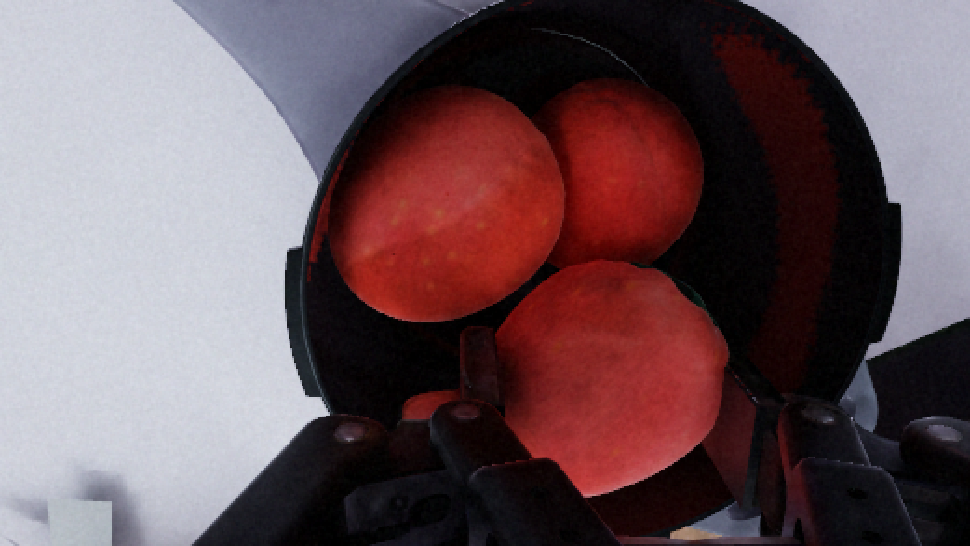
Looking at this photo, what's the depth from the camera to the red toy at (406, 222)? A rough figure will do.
About 14 cm
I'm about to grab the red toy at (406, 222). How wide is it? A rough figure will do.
About 5 cm
